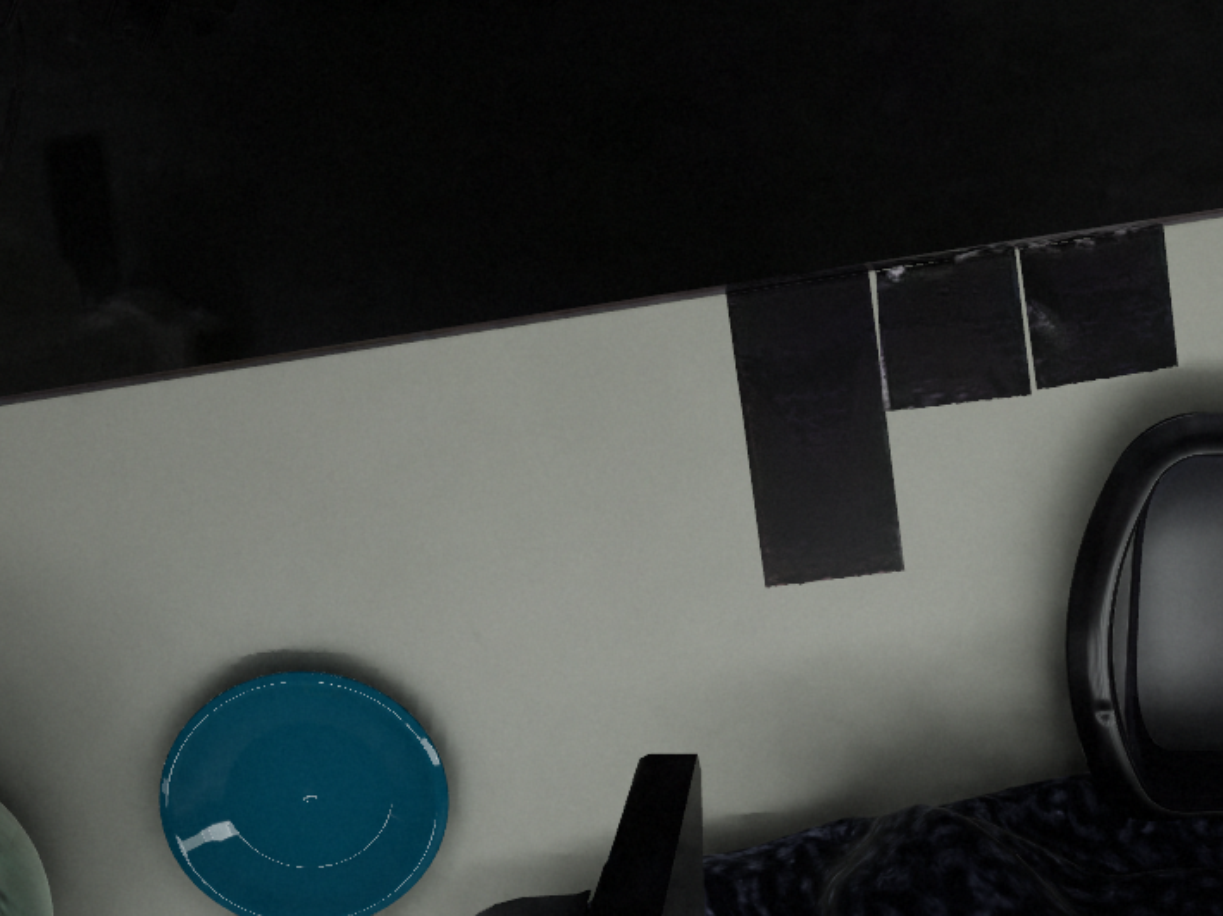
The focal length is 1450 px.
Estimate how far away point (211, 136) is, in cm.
122.3
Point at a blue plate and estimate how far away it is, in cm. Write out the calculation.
Position in the image: (343, 780)
Endpoints: (158, 793), (449, 793)
Apparent span = 449 - 158 = 291 px
Physical span ≈ 10.0 cm
Depth = focal length * physical span / apparent span = 1450 * 10.0 / 291 = 49.8 cm
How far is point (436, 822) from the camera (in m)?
0.52
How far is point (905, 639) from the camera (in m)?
0.52
